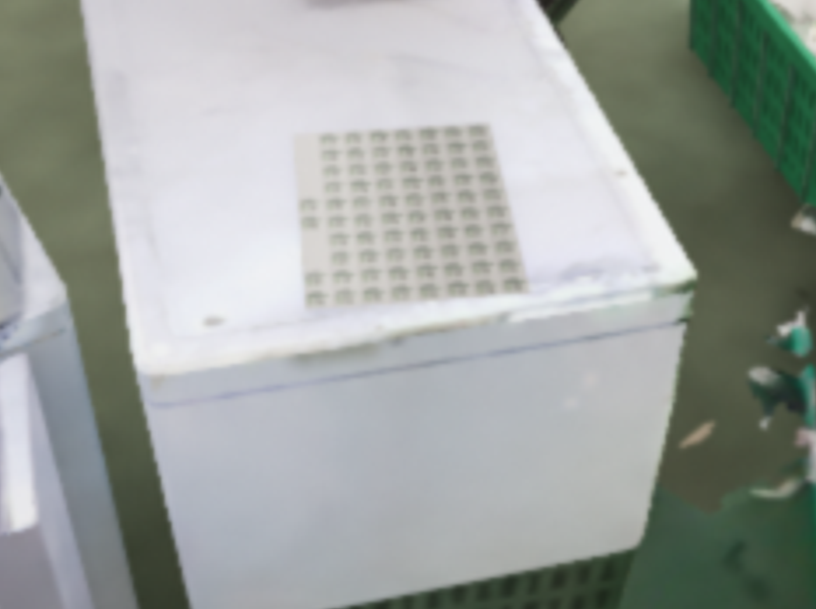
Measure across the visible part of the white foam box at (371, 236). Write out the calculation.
Real size ≈ 38.3 cm
Opposite edges: (123, 286), (643, 182)
Size in pixels = √((643 − 123)² + (286 − 182)²) = 530 px
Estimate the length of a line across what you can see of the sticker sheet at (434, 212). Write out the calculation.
Real size ≈ 15.4 cm
Opposite edges: (297, 222), (510, 207)
Size in pixels = √((510 − 297)² + (222 − 207)²) = 214 px
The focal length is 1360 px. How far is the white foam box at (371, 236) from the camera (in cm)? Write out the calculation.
Depth = focal length × real size ÷ size in pixels = 1360 × 38.3 ÷ 530 = 98.3 cm
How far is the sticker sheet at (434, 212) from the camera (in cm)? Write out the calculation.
Depth = focal length × real size ÷ size in pixels = 1360 × 15.4 ÷ 214 = 97.9 cm
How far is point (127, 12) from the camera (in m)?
1.18
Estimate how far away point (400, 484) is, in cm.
100.7
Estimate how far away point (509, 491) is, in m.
1.04
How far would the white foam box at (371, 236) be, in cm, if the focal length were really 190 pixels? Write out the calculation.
Depth = focal length × real size ÷ size in pixels = 190 × 38.3 ÷ 530 = 13.7 cm
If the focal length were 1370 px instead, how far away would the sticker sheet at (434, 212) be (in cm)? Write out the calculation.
Depth = focal length × real size ÷ size in pixels = 1370 × 15.4 ÷ 214 = 98.6 cm
